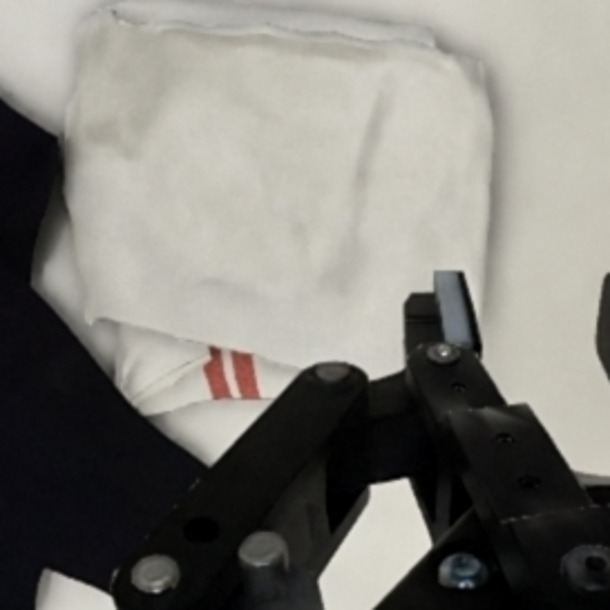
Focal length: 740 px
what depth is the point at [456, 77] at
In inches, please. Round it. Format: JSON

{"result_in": 10}

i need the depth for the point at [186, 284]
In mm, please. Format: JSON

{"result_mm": 318}

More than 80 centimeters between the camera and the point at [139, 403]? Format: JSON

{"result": false}

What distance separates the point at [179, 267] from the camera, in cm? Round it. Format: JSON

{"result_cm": 32}

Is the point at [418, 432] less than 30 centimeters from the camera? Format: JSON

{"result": true}

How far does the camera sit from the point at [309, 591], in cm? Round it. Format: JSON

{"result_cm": 8}

